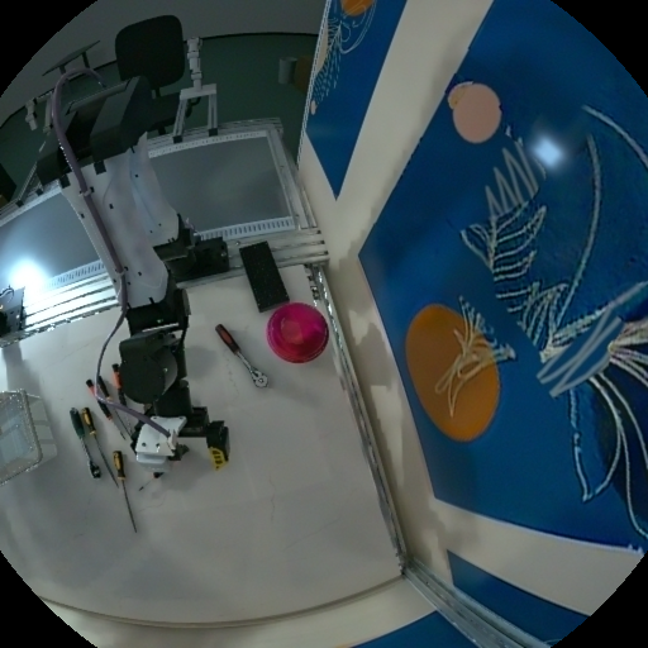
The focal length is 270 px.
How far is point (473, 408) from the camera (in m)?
0.24
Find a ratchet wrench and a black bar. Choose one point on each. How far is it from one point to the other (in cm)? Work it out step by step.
Ratchet wrench: at (93, 470), depth ≈ 33.6 cm
Black bar: at (263, 260), depth ≈ 53.8 cm
Difference in the image plane ≈ 52.4 cm
Depth difference = 53.8 − 33.6 = 20.2 cm
Distance = √(difference in the image plane² + depth difference²) = √(52.4² + 20.2²) = 56.2 cm
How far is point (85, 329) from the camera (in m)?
0.43
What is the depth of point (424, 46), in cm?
15.5
